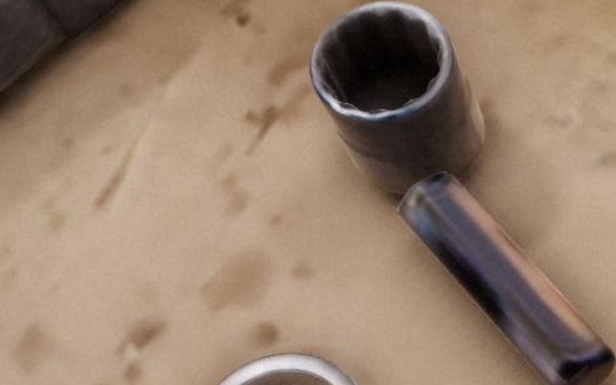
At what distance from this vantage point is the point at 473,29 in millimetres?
312

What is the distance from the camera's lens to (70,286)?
30.5 cm

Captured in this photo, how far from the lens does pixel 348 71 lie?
0.289 meters

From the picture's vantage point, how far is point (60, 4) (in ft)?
1.088

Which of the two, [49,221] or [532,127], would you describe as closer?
[532,127]

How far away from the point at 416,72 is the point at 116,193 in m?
0.072

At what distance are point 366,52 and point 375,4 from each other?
1.2cm

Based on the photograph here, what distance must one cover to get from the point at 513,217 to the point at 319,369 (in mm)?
50

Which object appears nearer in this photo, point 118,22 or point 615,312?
point 615,312

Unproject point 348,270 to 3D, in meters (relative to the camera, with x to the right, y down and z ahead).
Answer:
(0.008, 0.016, 0.288)

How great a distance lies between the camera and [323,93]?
10.80 inches

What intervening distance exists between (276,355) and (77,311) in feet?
0.166

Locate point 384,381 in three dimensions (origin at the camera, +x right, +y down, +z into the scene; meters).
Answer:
(0.014, 0.036, 0.273)

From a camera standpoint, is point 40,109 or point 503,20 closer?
point 503,20

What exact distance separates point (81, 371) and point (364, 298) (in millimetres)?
60

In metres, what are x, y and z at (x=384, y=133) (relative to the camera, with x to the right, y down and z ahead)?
(0.014, -0.011, 0.272)

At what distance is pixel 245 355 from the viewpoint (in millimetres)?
284

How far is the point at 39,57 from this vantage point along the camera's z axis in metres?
0.337

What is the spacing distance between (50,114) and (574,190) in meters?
0.124

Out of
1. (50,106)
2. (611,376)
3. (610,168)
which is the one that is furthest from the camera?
(50,106)

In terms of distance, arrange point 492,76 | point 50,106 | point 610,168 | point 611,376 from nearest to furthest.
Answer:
point 611,376, point 610,168, point 492,76, point 50,106

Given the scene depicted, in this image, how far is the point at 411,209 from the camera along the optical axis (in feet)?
0.896

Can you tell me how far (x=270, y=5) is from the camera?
1.091 feet
